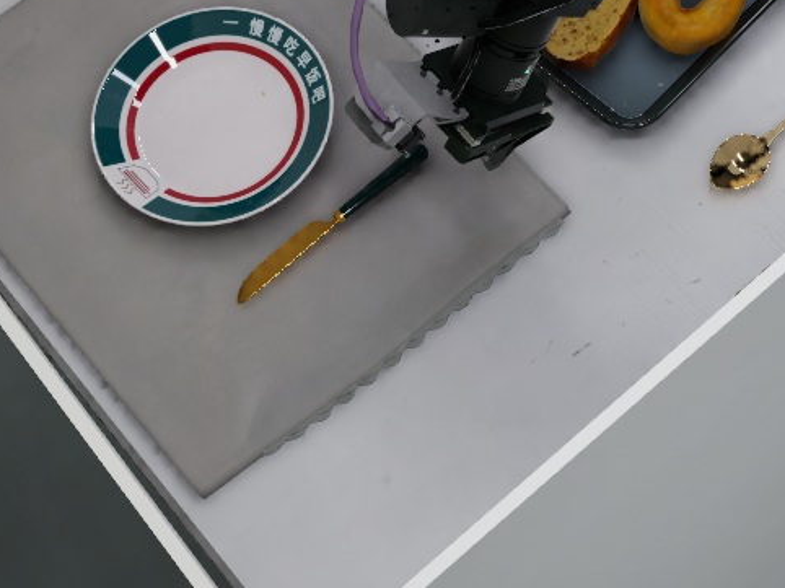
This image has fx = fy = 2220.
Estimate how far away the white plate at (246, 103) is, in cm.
185.9
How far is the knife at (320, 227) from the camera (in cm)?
178.2
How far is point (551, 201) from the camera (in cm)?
177.2
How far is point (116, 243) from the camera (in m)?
1.798
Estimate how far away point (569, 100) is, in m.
1.819
